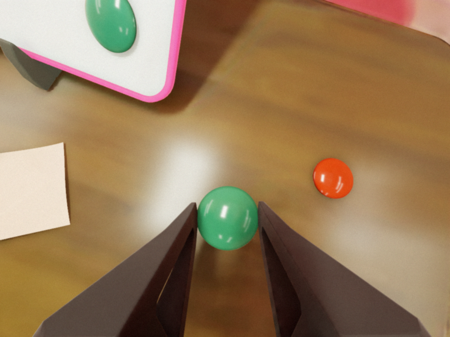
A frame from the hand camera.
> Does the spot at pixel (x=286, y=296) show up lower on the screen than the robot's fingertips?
Yes.
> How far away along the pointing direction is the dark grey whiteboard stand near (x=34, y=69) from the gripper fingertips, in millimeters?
About 100 mm.
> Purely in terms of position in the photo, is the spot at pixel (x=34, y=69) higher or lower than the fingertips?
Higher.
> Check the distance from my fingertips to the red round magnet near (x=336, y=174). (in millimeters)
About 118 mm.
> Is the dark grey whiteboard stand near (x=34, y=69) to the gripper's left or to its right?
Left.
